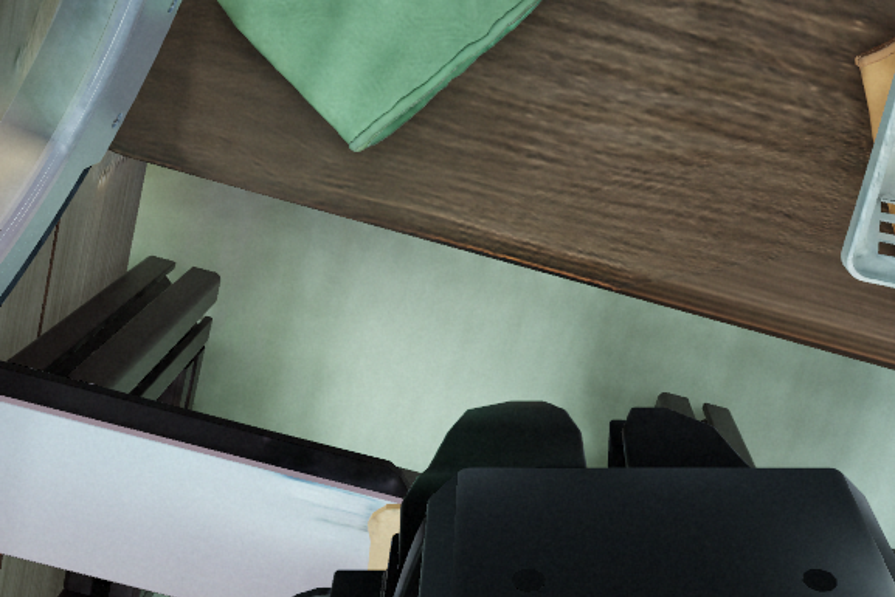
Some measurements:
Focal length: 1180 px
Estimate how far the spot at (289, 31) sits to the left or right of the gripper tips. (Unit: cm) Round it. Answer in a sentence.
The arm's lateral step to align the jaws with the spot at (289, 31) is 9 centimetres left.
The spot at (300, 200): left or right of the hand? Answer in a sentence.
Horizontally, the spot at (300, 200) is offset from the gripper to the left.
How much approach distance remains between the fingertips and the spot at (602, 171) (cm)? Round it. Answer in a sentence.
The forward distance from the fingertips along the gripper's pointing direction to the spot at (602, 171) is 31 centimetres.
